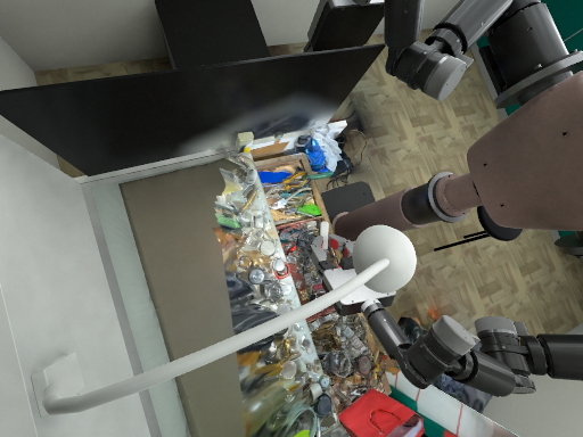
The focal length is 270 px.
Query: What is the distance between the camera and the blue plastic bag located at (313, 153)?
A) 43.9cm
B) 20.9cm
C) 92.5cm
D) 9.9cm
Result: C)
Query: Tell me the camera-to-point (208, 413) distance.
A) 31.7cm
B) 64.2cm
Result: B)
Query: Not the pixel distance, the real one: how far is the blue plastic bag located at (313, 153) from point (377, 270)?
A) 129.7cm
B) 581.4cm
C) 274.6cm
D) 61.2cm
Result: D)
